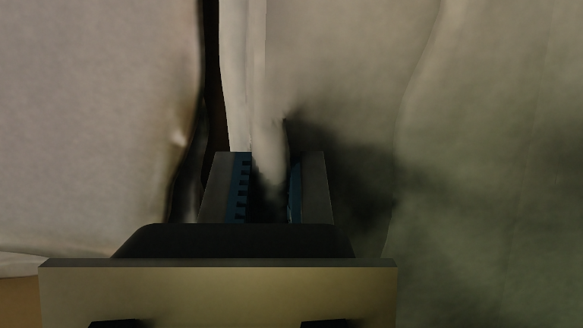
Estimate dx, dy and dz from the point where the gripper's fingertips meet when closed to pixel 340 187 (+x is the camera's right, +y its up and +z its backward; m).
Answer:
(0.020, 0.000, -0.014)

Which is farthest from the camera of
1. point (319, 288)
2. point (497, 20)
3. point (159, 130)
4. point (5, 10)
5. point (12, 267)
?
point (12, 267)

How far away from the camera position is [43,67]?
0.712ft

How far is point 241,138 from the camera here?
0.15 meters

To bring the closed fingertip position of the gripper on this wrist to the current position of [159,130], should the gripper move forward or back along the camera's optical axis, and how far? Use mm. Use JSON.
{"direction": "forward", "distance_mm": 92}

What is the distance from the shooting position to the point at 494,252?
16.9 centimetres

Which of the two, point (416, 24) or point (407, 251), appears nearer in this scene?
point (416, 24)

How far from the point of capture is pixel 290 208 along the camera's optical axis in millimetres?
120

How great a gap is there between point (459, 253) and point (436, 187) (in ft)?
0.08

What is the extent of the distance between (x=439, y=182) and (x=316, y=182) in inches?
1.98

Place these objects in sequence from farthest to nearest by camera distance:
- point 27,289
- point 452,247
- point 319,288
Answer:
point 27,289 → point 452,247 → point 319,288

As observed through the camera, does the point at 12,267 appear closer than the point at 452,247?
No

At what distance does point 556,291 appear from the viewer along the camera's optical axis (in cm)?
18.0

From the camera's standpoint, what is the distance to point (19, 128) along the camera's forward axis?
0.23m

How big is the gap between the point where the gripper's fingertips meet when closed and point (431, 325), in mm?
77

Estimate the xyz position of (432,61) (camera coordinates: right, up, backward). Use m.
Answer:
(0.036, 0.026, -0.139)

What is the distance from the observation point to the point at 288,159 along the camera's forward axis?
0.424ft

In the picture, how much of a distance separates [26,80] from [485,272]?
18.8 centimetres

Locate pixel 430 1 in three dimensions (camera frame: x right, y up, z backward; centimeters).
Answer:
(3.5, 4.1, -13.6)

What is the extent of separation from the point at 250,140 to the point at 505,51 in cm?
6.9

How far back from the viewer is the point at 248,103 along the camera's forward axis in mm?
135

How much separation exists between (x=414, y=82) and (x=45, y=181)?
0.18m

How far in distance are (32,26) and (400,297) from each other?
169mm

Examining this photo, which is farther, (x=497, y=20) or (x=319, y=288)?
(x=497, y=20)

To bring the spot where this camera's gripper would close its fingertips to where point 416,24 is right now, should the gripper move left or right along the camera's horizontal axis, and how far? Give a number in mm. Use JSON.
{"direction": "right", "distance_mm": 37}

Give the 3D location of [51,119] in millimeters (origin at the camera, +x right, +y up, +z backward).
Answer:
(-101, 19, -228)

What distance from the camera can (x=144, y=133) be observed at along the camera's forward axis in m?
0.23
